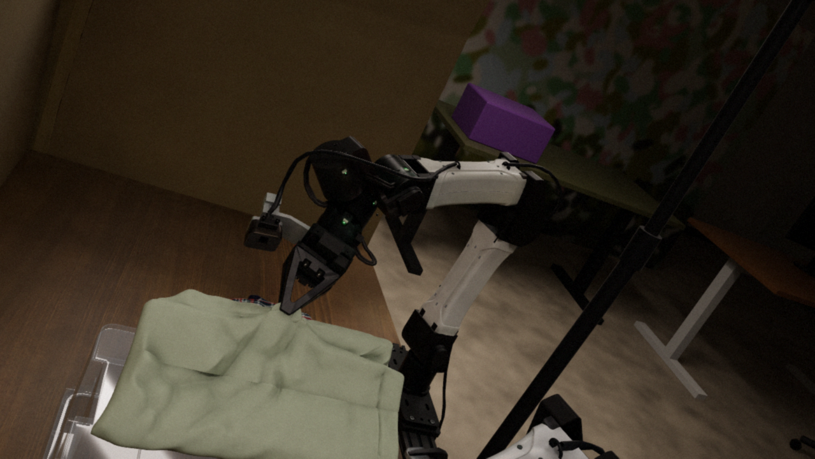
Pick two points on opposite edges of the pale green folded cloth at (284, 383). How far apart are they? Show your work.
Actual size ≈ 33.2 cm
Edges: (124, 364), (401, 397)
Apparent size = sqrt((401 - 124)^2 + (397 - 364)^2) = 279 px
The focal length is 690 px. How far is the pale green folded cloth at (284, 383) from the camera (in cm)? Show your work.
Distance = focal length * actual size / apparent size = 690 * 33.2 / 279 = 82.1 cm
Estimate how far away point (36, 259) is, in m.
1.151
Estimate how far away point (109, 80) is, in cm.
141.9
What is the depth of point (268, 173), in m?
1.587
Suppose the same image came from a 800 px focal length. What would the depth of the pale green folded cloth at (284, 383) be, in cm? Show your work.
Distance = focal length * actual size / apparent size = 800 * 33.2 / 279 = 95.2 cm
